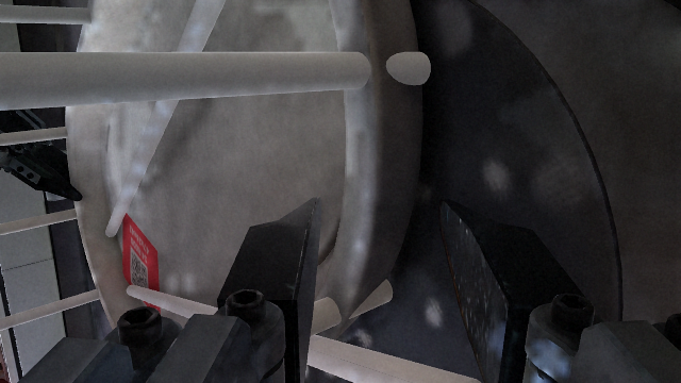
- Say how far the tool tip is from the spot at pixel <515, 206>.
- My estimate: 4.0 centimetres.
- my fingertips and the spot at pixel <272, 20>: how far apart?
- 11.5 centimetres away.
- Relative to the gripper's current aim, how far over and up or down is the spot at pixel <222, 246>?
- It needs 8.2 centimetres to the left and 8.2 centimetres down.
